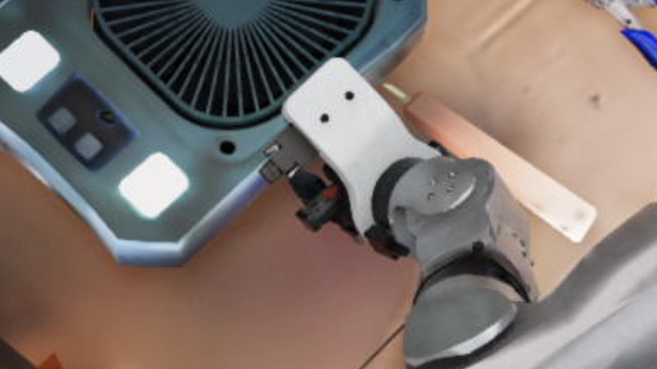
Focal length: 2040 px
- Distance of the surface at 371,190 from the lens? A rough figure will do.
- approx. 117 centimetres
- Distance of the surface at 556,356 from the lens? A rough figure will do.
- approx. 92 centimetres
- Distance of the surface at 241,183 from the lens? A rough figure will do.
- approx. 125 centimetres
- Distance of the surface at 366,122 from the lens? A rough figure will do.
- approx. 116 centimetres
- Distance of the surface at 207,227 from the lens? A rough figure will do.
- approx. 125 centimetres
- Distance of the surface at 65,34 from the lens? A rough figure will do.
- approx. 129 centimetres
